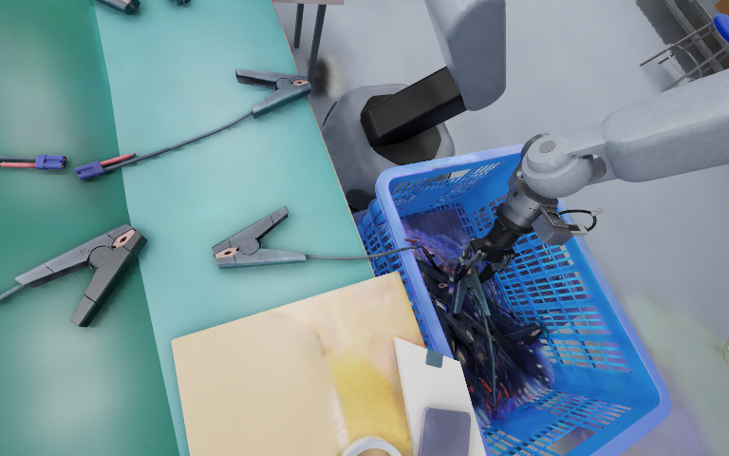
The distance from the camera to the spot at pixel [332, 245] is 482 mm.
Of the cable clamp at [275, 101] and the blue plastic crate at [649, 408], the more distant from the viewpoint is the blue plastic crate.
The distance from the camera to the spot at pixel [583, 331] exceeds that to the spot at pixel [84, 278] by 1140 mm.
The cable clamp at [275, 101] and the spot at pixel [332, 245] are 260 mm apart.
As the crow flies, the board at [238, 370] to the blue plastic crate at [649, 408] is 769 mm.
